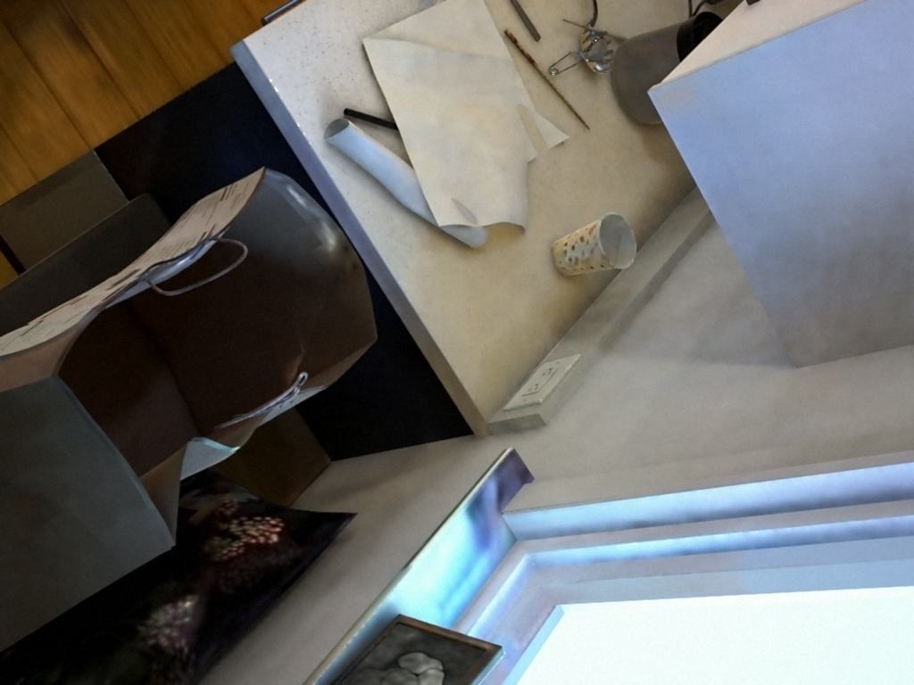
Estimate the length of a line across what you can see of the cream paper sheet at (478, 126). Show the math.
Actual span ≈ 36.8 cm
Edge pixels: (425, 9), (526, 232)
Span in the image = √((526 − 425)² + (232 − 9)²) = 245 px
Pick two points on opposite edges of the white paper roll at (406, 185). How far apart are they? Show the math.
Actual span ≈ 28.4 cm
Edge pixels: (329, 124), (481, 244)
Span in the image = √((481 − 329)² + (244 − 124)²) = 194 px
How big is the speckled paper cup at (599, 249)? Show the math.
Actual span ≈ 13.2 cm
Edge pixels: (558, 272), (632, 231)
Span in the image = √((632 − 558)² + (272 − 231)²) = 85 px
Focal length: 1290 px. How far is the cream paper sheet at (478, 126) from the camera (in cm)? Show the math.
Distance = focal length × actual span / span in the image = 1290 × 36.8 / 245 = 193.8 cm
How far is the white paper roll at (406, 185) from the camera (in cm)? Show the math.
Distance = focal length × actual span / span in the image = 1290 × 28.4 / 194 = 188.8 cm
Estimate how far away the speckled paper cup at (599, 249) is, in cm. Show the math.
Distance = focal length × actual span / span in the image = 1290 × 13.2 / 85 = 200.3 cm
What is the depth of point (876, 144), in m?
1.31
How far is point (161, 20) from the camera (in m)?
2.71
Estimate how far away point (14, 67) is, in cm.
246.2
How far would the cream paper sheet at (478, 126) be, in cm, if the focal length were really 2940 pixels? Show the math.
Distance = focal length × actual span / span in the image = 2940 × 36.8 / 245 = 441.6 cm
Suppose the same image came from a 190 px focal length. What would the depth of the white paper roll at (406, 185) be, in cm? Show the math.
Distance = focal length × actual span / span in the image = 190 × 28.4 / 194 = 27.8 cm
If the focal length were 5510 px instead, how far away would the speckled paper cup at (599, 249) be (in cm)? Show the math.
Distance = focal length × actual span / span in the image = 5510 × 13.2 / 85 = 855.7 cm
